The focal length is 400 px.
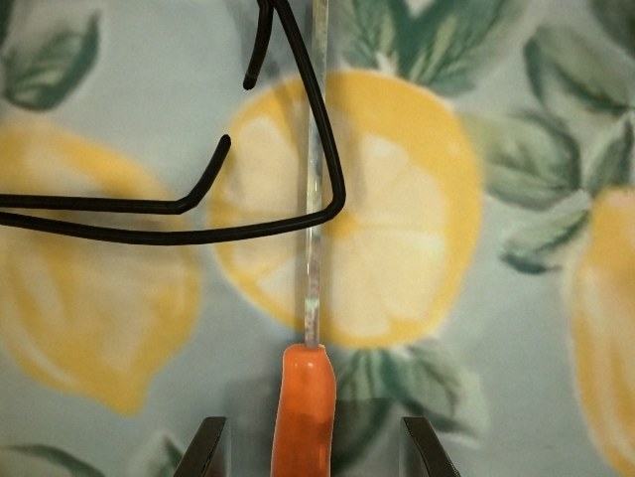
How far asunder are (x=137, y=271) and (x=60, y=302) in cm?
2.4

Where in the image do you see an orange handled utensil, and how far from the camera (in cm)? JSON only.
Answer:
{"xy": [303, 372], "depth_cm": 10.3}

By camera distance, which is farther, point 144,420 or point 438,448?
point 144,420

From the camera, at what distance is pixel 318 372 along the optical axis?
103mm

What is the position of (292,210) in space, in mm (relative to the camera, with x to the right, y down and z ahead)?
(-7, -8, 112)

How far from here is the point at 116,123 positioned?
109 mm

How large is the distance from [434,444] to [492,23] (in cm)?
10.8

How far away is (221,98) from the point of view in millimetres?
109

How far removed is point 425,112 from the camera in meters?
0.110

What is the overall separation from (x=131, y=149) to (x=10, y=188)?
3.5 cm

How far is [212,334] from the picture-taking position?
0.114 m

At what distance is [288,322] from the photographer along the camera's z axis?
0.114 meters

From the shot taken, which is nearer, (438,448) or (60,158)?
(438,448)

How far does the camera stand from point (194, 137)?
0.360ft

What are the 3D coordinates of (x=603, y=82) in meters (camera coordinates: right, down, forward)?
(0.078, -0.042, 0.110)

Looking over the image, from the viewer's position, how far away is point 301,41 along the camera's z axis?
91 mm

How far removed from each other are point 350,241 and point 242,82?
0.052 m
